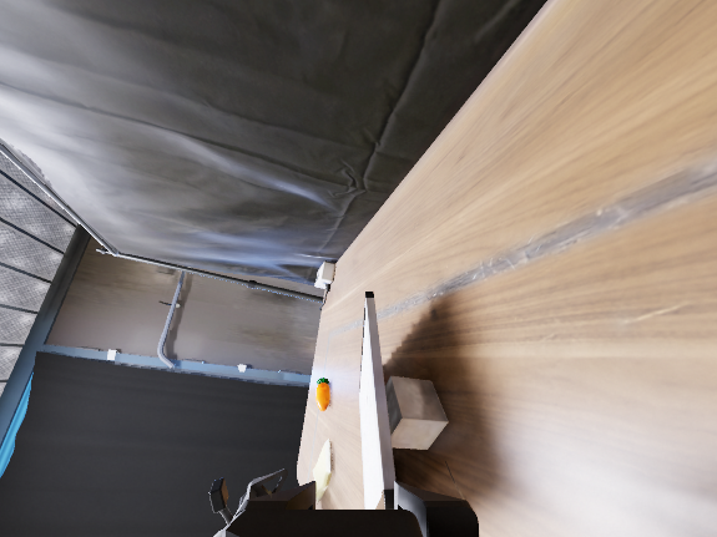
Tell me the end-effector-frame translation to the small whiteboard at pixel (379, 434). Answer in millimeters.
21 mm right, 12 mm up and 62 mm forward
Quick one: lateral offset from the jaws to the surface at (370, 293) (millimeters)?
20 mm right
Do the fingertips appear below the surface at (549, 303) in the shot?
yes
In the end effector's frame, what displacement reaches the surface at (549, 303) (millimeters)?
149 mm right, 119 mm up and 26 mm forward
